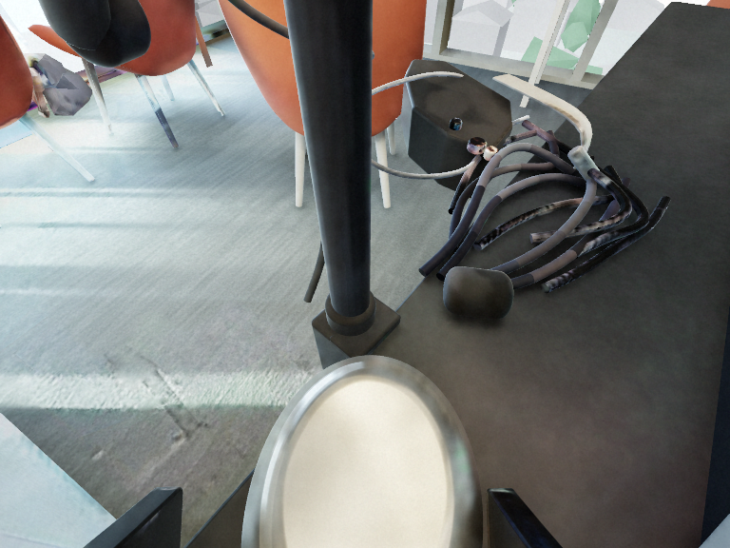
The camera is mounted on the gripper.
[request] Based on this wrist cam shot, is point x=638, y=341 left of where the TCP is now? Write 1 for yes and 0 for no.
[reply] 0
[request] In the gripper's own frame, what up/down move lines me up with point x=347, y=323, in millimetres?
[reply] Go 50 mm up.
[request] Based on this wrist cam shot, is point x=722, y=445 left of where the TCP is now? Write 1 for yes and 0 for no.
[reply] 0
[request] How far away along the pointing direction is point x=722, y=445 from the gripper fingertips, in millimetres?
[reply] Looks like 35 mm.
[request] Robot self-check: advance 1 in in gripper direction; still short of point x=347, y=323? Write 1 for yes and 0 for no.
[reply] 1
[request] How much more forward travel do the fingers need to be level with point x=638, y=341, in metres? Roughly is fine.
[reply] Around 0.07 m forward.
